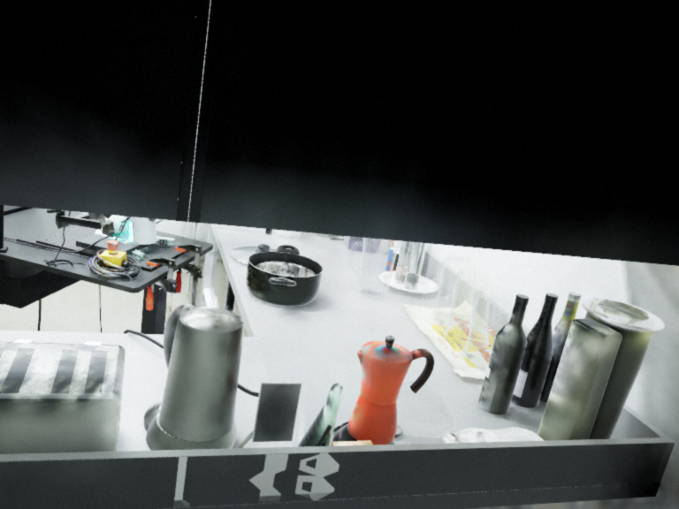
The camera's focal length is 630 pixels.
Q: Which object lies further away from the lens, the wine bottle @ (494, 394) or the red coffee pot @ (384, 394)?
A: wine bottle
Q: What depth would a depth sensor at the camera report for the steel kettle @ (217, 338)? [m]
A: 1.11
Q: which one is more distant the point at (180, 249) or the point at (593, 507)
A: point at (180, 249)
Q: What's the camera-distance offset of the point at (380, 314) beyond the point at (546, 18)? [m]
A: 1.09
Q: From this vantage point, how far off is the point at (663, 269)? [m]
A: 1.40
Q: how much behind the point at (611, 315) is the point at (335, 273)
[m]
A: 1.04
